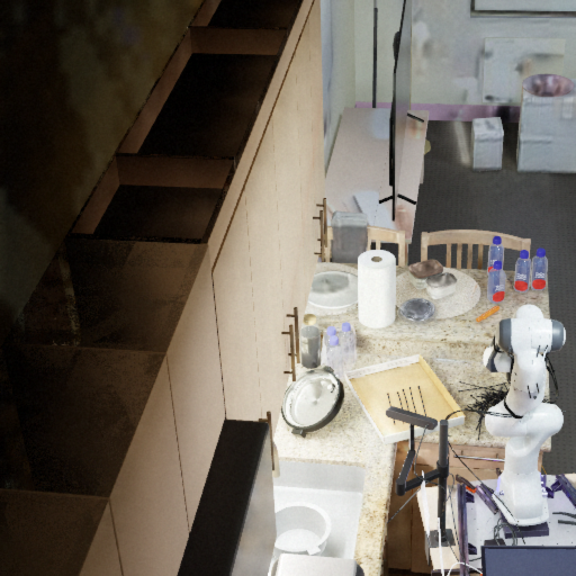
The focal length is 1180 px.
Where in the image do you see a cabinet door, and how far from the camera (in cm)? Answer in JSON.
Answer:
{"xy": [295, 313], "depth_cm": 359.7}

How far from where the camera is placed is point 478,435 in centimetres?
433.0

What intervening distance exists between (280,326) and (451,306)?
1.47 m

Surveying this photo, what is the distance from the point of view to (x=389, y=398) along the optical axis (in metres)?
4.53

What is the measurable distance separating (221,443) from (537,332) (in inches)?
55.61

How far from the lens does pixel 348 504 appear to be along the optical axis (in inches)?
168.52

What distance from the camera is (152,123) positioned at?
10.378 feet

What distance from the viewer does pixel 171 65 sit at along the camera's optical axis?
131.03 inches

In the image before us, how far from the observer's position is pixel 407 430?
4.32 meters

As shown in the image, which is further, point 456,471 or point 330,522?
point 456,471

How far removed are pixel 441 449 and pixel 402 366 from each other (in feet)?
3.00

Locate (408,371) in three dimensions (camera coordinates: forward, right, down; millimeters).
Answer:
(4663, 478, 331)

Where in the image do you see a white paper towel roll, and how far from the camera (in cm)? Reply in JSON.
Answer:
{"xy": [372, 304], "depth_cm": 465.4}

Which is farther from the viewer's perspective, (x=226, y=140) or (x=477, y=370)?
(x=477, y=370)

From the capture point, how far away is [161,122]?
3.18 metres

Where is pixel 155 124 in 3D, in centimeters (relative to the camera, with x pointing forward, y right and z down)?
(316.7, -35.5, -44.0)

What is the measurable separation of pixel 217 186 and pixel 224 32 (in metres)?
0.82

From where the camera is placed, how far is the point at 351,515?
13.889 ft

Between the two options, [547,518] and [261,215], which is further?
[547,518]
